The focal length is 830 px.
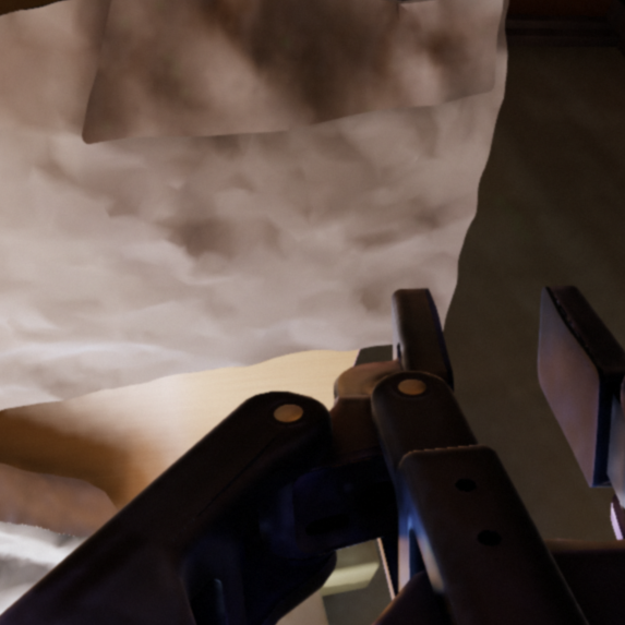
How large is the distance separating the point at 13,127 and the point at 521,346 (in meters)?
0.672

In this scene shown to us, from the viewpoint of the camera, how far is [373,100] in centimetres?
17.5

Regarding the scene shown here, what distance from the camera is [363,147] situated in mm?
192

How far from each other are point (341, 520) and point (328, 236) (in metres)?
0.095

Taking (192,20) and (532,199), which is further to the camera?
(532,199)

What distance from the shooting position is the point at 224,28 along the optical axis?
0.523ft

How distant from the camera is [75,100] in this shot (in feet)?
0.534

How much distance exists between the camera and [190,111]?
0.164m

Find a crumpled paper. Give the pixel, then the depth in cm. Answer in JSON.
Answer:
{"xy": [26, 159], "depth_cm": 16.8}

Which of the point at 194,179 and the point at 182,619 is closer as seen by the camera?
the point at 182,619

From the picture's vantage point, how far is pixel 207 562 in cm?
10.0

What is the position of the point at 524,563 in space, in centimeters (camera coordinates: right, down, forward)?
(2.1, 2.4, 8.4)

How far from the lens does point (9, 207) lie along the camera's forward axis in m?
0.177

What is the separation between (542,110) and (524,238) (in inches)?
9.54

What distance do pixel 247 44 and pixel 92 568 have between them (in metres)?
0.106

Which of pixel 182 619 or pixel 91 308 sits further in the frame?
pixel 91 308

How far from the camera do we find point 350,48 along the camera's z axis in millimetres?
172

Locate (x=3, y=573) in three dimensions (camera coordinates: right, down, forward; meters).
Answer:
(-0.101, 0.084, 0.283)
